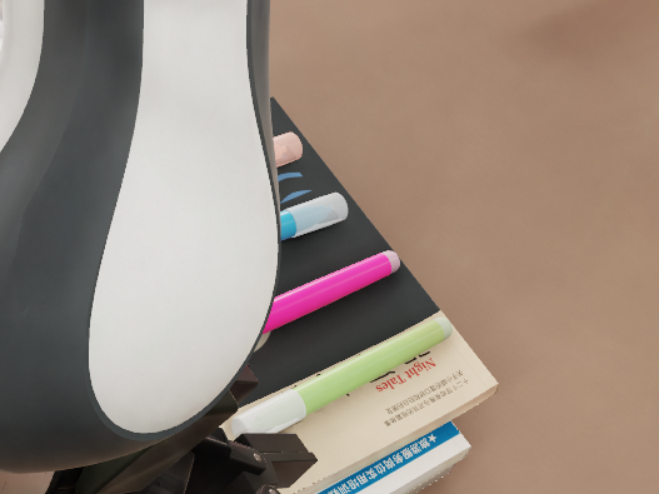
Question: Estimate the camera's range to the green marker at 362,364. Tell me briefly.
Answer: The green marker at 362,364 sits about 29.3 inches away.

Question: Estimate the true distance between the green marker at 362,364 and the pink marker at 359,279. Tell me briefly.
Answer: They're about 2.1 inches apart.

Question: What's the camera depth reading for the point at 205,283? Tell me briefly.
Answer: About 13.4 inches.

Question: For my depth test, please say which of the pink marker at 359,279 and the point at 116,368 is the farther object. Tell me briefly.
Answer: It's the pink marker at 359,279.

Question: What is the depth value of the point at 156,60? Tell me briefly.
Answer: The point at 156,60 sits about 12.5 inches away.

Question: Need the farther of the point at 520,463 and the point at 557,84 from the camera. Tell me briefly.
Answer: The point at 557,84 lies farther out.

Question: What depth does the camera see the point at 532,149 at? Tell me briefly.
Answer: Approximately 37.7 inches.

